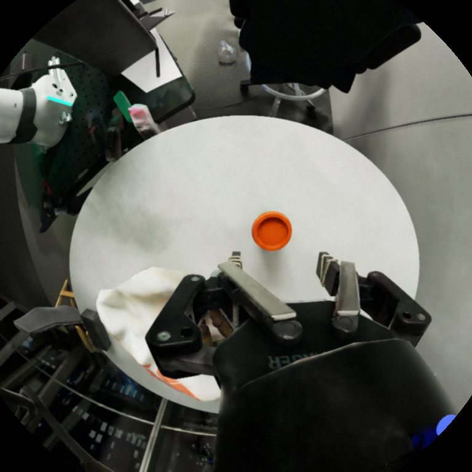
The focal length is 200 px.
**What forward advance puts the fingertips level with the papers at (142, 77)?**
Approximately 18.1 cm.

**Pixel (83, 214) is how far from the camera?**
Approximately 30.6 cm.

**What's the lateral misalignment of the papers at (142, 77) relative to the jaws?**
Left 22.9 cm.

**Distance from the jaw tips to pixel (122, 166) along the approach axis?**
Approximately 13.2 cm.

**Please estimate the fingertips' distance from pixel (139, 184).**
Approximately 24.7 cm.

**What move in the plane normal to the approach direction makes the tool tip face pixel (122, 166) head-on?**
Left 23.3 cm, up 9.6 cm.

